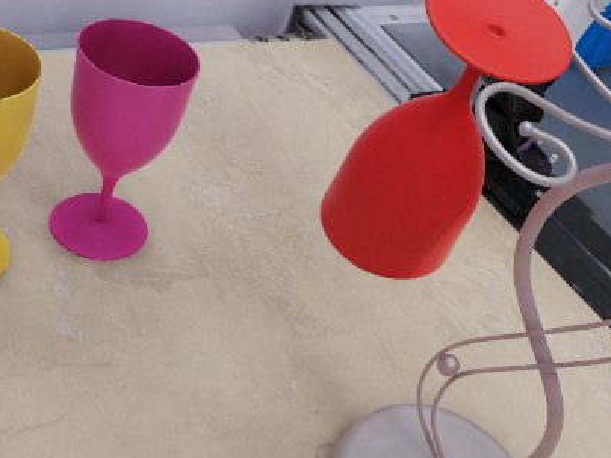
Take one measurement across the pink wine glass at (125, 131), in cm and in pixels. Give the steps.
Physical span ≈ 18.4 cm
Endpoints: (106, 261), (143, 21)
Apparent span = √((143 - 106)² + (261 - 21)²) = 243 px
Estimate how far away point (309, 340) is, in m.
0.70
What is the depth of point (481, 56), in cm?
41.6
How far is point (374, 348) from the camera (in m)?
0.72
